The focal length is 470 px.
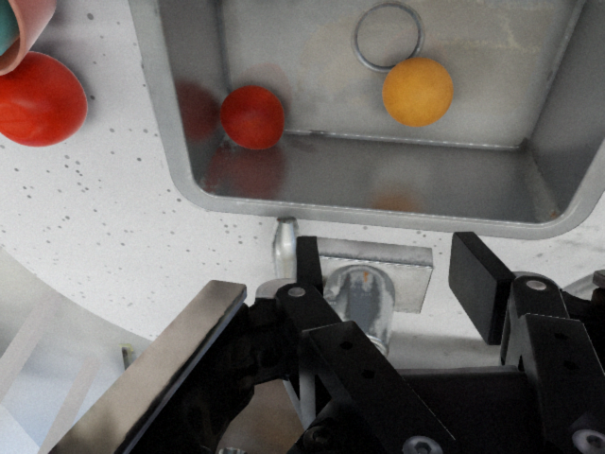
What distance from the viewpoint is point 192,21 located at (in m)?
0.257

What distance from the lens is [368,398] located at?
0.078 m

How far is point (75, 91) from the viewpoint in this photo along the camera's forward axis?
0.804ft

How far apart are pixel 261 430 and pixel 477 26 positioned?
0.333m

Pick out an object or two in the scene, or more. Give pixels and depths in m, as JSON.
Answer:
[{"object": "red fruit", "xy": [263, 121], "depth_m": 0.299}, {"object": "orange fruit", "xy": [422, 91], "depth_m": 0.266}]

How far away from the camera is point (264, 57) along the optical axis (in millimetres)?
304

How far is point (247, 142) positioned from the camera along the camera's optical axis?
30.9cm

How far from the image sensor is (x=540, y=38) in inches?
10.83

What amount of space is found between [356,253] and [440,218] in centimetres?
5.7

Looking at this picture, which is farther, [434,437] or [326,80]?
[326,80]

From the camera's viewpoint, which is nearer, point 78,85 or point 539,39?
point 78,85

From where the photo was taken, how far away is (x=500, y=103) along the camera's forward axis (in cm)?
30.6

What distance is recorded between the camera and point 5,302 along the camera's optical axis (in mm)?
1494

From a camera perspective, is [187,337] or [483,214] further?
[483,214]

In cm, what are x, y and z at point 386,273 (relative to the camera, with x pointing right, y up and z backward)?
(5.4, -3.0, -30.6)

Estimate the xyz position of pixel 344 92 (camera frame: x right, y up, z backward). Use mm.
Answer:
(28, 90, -314)

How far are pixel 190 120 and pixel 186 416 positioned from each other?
8.60 inches

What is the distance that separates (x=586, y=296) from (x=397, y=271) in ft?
0.411
